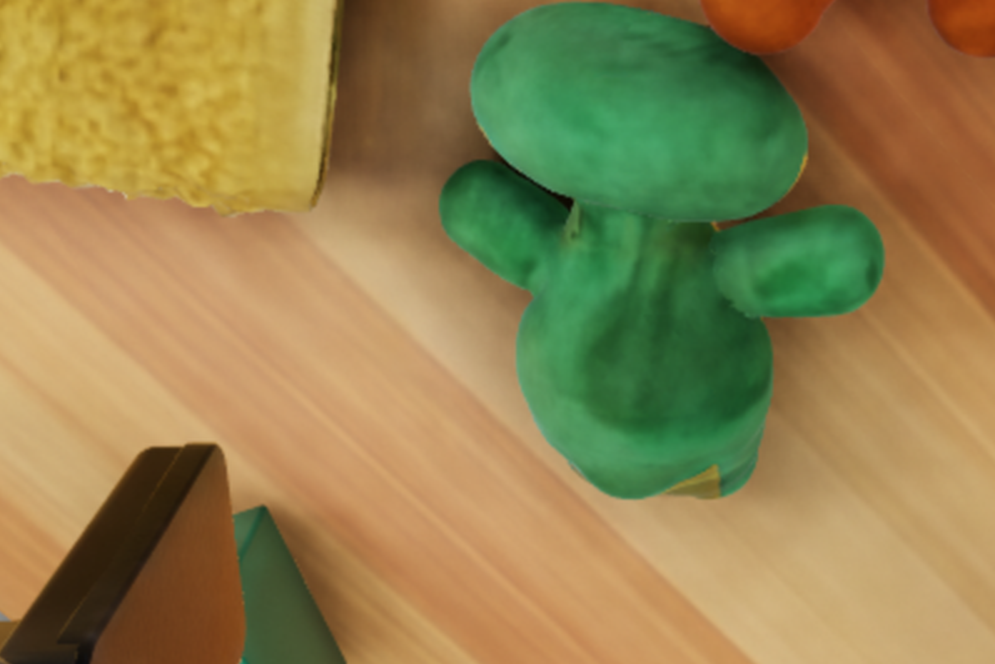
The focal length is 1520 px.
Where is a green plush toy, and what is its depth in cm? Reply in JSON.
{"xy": [567, 101], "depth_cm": 17.0}
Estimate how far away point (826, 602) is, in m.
0.226
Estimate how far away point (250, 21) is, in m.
0.171
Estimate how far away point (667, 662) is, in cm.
23.0
